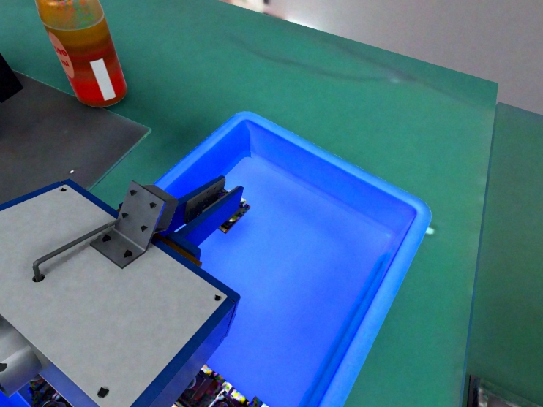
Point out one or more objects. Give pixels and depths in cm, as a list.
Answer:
- drink bottle [91,67]: 41.9 cm

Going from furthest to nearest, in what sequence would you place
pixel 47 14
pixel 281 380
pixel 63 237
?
1. pixel 47 14
2. pixel 281 380
3. pixel 63 237

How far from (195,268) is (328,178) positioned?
0.748ft

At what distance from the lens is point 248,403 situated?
0.277 m

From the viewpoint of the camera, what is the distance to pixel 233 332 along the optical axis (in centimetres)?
31.1

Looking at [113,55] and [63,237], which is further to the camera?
[113,55]

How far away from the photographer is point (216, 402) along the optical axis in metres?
0.270

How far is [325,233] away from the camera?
37.7 cm

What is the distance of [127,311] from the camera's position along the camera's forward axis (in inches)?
6.54

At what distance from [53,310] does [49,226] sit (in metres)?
0.061

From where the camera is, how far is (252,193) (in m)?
0.403

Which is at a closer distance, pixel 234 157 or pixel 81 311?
pixel 81 311

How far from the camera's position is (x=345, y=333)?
312 mm

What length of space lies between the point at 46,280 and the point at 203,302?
0.082 metres

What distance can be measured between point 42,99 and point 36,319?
0.451m

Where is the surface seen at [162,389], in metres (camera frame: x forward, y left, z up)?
(0.144, 0.048, -0.083)

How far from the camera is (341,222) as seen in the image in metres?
0.386

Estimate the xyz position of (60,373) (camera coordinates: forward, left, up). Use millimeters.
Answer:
(143, 94, -76)
